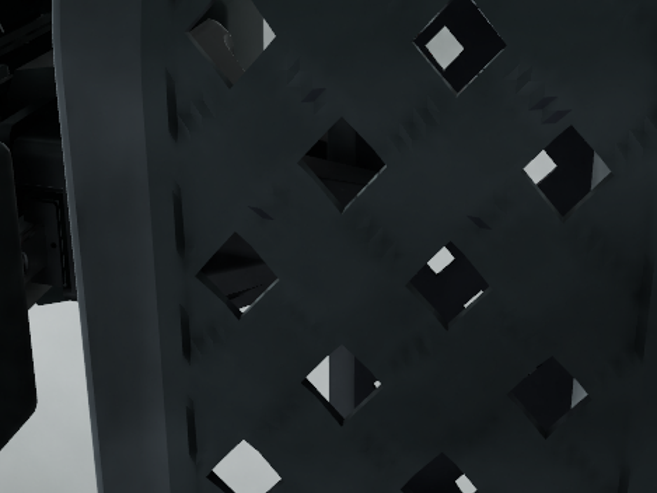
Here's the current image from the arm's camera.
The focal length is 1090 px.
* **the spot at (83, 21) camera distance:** 4 inches
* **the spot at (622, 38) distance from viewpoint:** 4 inches
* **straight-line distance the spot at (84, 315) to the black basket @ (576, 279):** 2 inches
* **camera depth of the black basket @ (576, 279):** 4 inches
